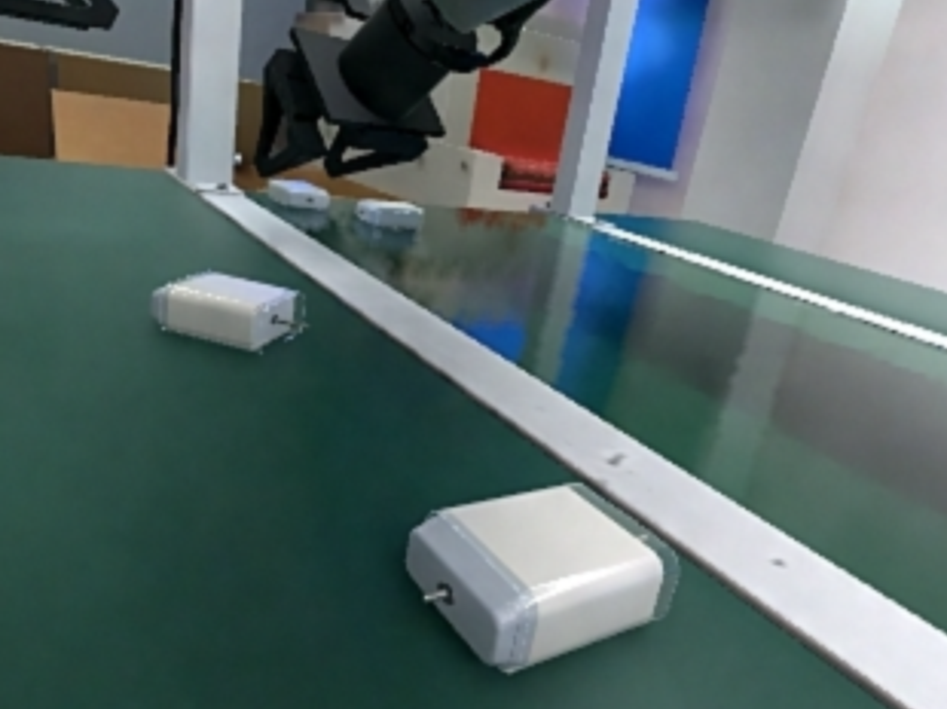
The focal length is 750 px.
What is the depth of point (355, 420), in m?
0.267
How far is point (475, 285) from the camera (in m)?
0.506
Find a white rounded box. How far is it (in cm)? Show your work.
Location: (248, 322)
Opposite edges: (152, 293), (308, 328)
Size in the image = √((308 − 152)² + (328 − 293)²) = 160 px
Real size ≈ 6.6 cm
Distance = focal length × real size ÷ size in the image = 750 × 6.6 ÷ 160 = 30.9 cm
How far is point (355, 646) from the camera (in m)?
0.160
